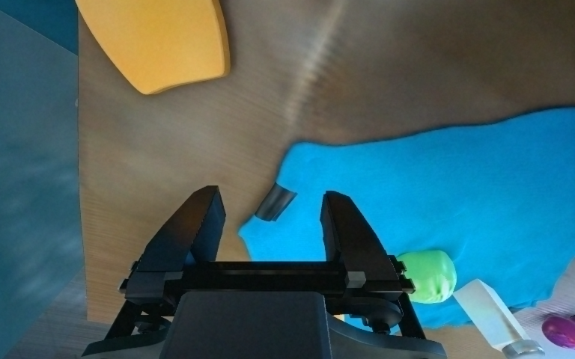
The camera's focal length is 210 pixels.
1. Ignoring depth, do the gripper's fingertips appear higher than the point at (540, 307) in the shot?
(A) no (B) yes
B
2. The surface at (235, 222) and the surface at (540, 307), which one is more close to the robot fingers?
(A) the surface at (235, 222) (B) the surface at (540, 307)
A
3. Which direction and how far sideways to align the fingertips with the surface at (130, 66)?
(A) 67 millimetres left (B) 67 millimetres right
A
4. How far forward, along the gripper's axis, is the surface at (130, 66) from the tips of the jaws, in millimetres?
30 millimetres.
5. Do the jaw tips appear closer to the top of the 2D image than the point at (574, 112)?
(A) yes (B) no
B
